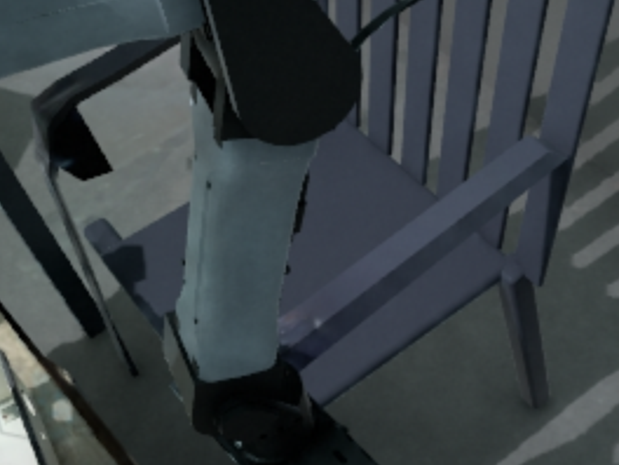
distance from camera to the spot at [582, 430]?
1.36 m
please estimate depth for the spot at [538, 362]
1.27 m
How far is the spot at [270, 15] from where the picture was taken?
0.37 m
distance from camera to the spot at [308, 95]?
0.41 m
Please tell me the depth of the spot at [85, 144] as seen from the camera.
1.18 m
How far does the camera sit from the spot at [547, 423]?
1.38 m
